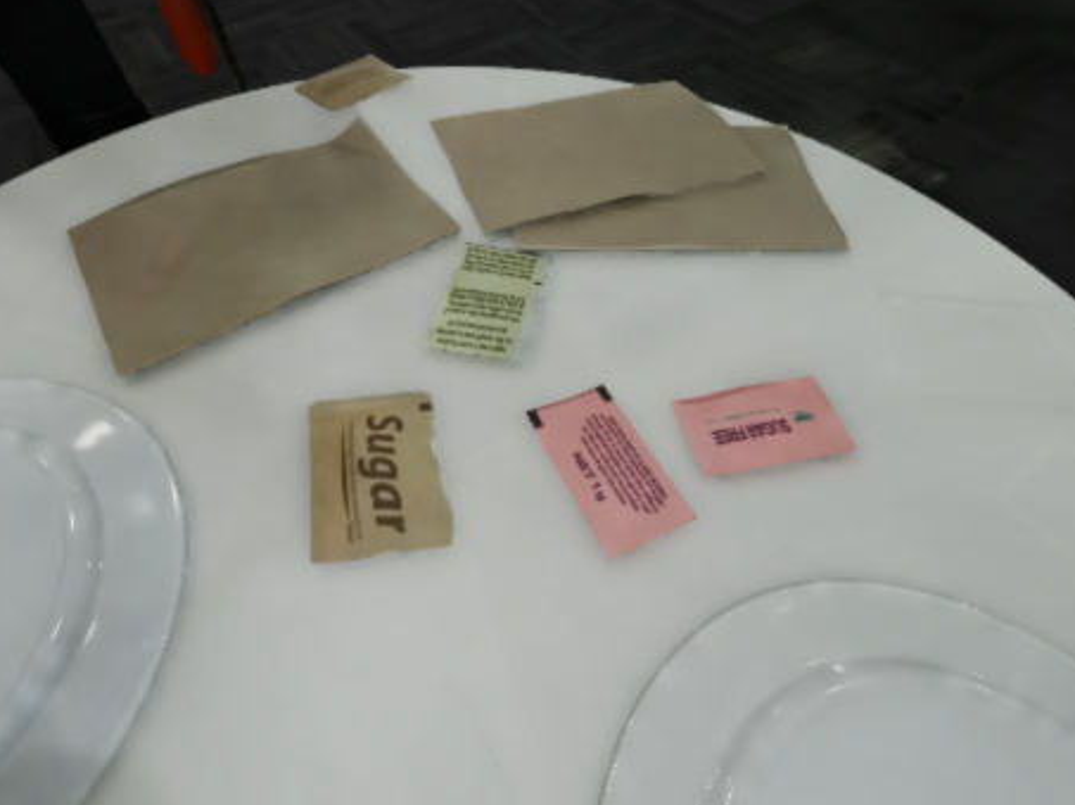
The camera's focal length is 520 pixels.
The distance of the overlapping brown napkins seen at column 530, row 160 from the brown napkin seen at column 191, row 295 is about 18.8 centimetres.
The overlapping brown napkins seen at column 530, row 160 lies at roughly 28.8 centimetres from the camera.
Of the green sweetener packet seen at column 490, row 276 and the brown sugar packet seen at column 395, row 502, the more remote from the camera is the green sweetener packet.
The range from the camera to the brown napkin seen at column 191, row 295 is 23.6 centimetres.
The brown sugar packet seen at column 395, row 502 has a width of 4.6 centimetres.
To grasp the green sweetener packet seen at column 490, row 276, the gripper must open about 4.4 centimetres.
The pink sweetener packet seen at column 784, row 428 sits 19.9 centimetres from the camera.
